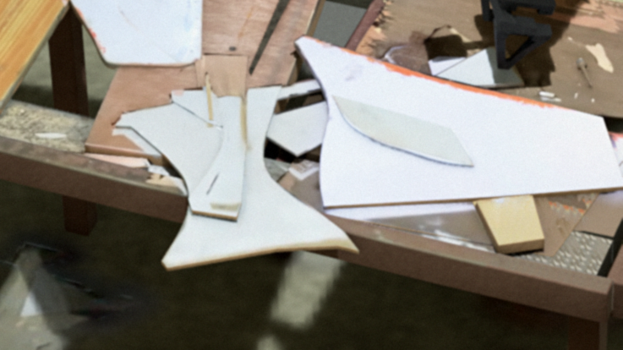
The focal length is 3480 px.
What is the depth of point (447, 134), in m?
3.964
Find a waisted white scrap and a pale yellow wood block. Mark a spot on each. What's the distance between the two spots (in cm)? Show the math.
Waisted white scrap: at (209, 237), depth: about 383.7 cm
Pale yellow wood block: at (507, 231), depth: about 383.2 cm
Difference in the image plane: about 32.8 cm
Depth difference = 383.7 - 383.2 = 0.5 cm
Distance = sqrt(difference in the image plane^2 + depth difference^2) = sqrt(32.8^2 + 0.5^2) = 32.8 cm
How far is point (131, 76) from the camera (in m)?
4.080
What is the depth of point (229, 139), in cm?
396.1
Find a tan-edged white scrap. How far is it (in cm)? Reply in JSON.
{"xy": [215, 199], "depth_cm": 387.6}
